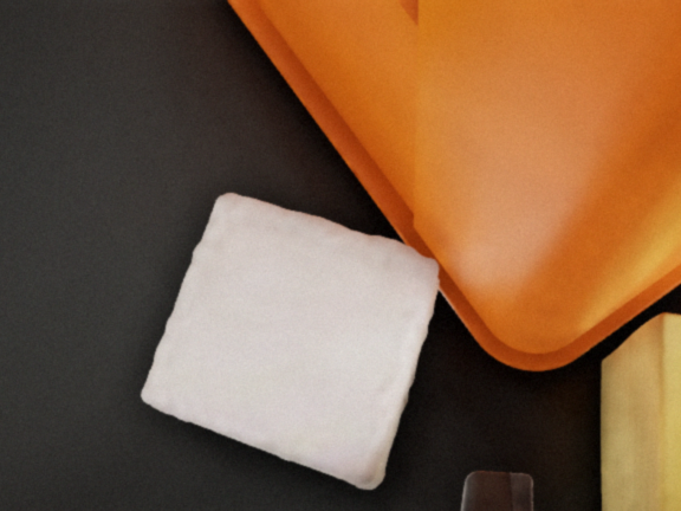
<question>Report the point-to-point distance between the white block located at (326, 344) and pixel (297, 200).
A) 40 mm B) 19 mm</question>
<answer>A</answer>
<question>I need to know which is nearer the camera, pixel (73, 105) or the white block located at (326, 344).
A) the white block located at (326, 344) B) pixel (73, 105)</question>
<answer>A</answer>
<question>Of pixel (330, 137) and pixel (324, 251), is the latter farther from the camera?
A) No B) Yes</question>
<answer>A</answer>
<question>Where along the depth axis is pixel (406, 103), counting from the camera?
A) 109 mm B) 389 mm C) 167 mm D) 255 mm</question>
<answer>A</answer>
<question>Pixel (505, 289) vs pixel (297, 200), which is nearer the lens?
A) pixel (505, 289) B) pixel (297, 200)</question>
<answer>A</answer>
